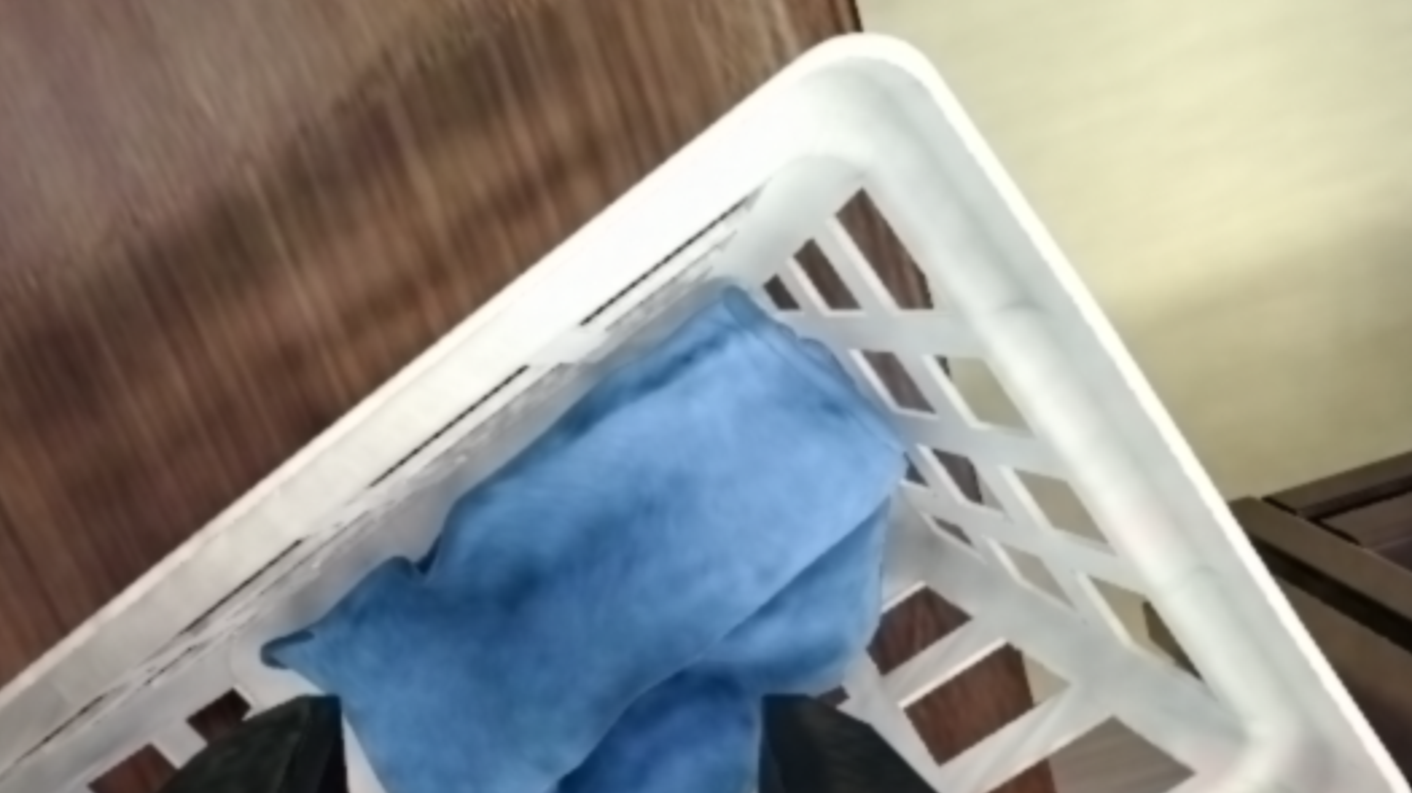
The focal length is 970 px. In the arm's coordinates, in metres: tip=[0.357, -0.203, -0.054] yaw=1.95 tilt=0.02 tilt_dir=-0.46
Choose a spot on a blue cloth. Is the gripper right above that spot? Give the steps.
Blue cloth: at (488, 708)
Where the gripper would land: (563, 710)
Gap right in the image ≈ -0.012 m
Gap up in the image ≈ -0.006 m
Image right, in the arm's axes = (cos(yaw), sin(yaw)) = (cos(1.95), sin(1.95)) = (-0.370, 0.929)
Image up, in the arm's axes = (-sin(yaw), cos(yaw)) = (-0.929, -0.370)
Move = gap right × image right + gap up × image up = -0.012 × (-0.370, 0.929) + (-0.006) × (-0.929, -0.370) = (0.010, -0.009) m
New position = tip + move = (0.357, -0.203) + (0.010, -0.009) = (0.367, -0.212) m
Length of the move = √(0.010² + (-0.009)²) = 0.013 m
Lined up (within 0.02 m)? 0.013 < 0.02, so yes
